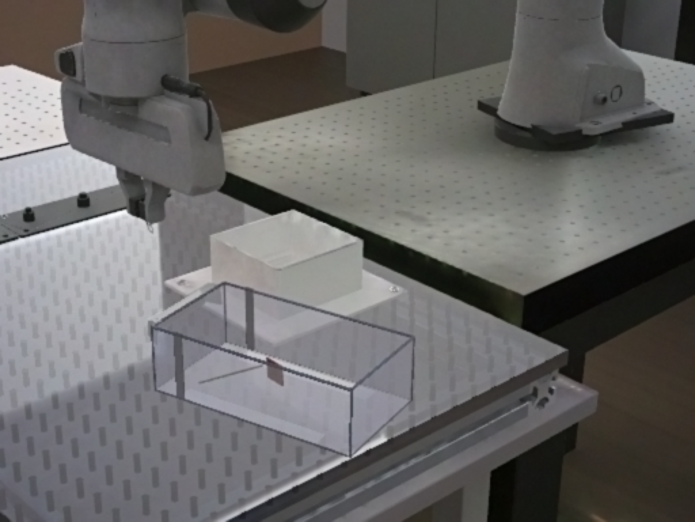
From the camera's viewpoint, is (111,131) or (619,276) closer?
(111,131)

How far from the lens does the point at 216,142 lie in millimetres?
980

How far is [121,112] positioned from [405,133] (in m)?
0.660

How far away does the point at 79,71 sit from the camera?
1.021m

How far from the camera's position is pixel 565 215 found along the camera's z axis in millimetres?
1341

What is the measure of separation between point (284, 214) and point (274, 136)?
1.270 feet

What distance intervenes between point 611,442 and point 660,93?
0.813m

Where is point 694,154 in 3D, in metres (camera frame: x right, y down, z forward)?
(0.451, -0.138, 1.544)

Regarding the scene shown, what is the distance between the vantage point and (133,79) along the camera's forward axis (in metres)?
0.982

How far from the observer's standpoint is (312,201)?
4.494 ft

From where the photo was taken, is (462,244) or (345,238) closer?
(345,238)

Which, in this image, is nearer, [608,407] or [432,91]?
[432,91]

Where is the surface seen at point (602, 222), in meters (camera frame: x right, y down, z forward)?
(0.284, -0.043, 1.324)

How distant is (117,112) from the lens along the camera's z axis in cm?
101.0

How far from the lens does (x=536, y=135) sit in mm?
1538

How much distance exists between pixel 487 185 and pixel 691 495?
1.027 metres

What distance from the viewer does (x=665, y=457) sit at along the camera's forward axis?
2.295 metres
